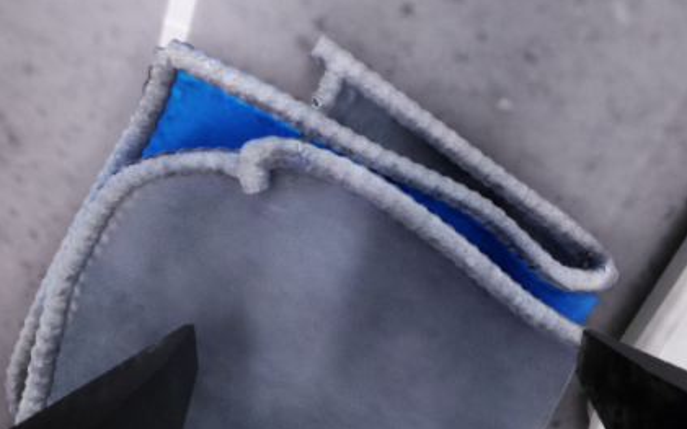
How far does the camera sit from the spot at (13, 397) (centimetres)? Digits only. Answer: 11.0
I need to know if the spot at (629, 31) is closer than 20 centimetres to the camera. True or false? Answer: true
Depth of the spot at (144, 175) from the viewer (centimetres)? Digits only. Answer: 8.8
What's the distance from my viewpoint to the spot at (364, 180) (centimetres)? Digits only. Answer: 8.7
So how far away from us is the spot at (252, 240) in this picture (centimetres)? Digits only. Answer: 9.6
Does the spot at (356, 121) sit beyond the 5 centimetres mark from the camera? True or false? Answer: true
